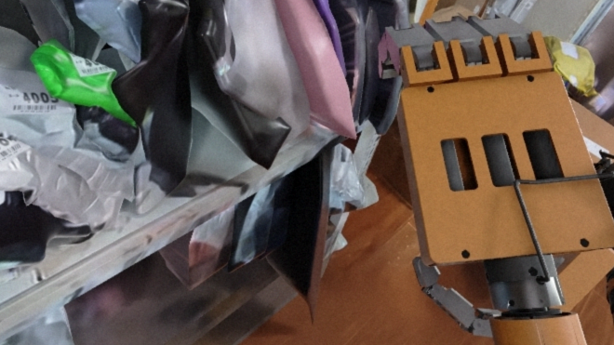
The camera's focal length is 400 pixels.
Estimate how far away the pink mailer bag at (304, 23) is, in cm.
68.0
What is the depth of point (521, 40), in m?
0.30
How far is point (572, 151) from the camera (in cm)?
26.5
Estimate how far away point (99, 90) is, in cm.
44.5
